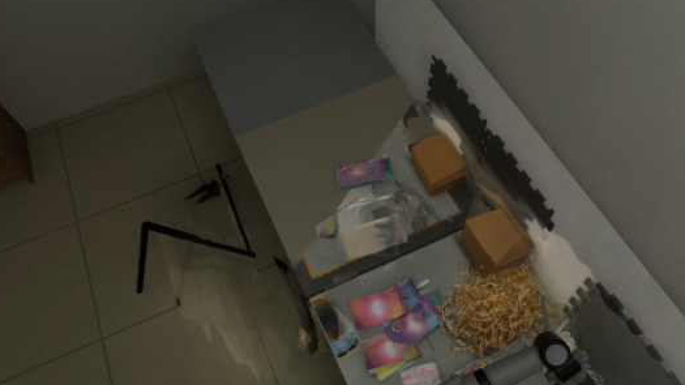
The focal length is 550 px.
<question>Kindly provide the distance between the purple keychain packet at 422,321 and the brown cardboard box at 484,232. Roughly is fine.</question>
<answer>about 0.3 m</answer>
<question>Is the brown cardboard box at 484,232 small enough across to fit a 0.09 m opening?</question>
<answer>no</answer>
